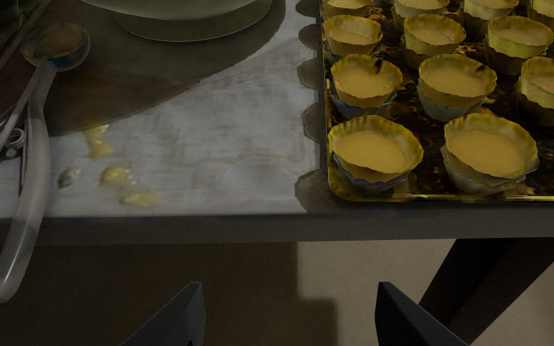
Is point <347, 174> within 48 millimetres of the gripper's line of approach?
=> Yes
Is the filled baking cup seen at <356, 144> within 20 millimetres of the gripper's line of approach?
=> No
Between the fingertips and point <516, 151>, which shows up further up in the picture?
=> Point <516, 151>
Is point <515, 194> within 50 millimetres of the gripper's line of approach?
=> No
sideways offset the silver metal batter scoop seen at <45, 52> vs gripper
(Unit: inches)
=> 7 inches to the left
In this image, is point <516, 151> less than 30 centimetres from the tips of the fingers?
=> Yes
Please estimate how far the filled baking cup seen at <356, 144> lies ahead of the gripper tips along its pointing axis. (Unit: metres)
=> 0.10 metres
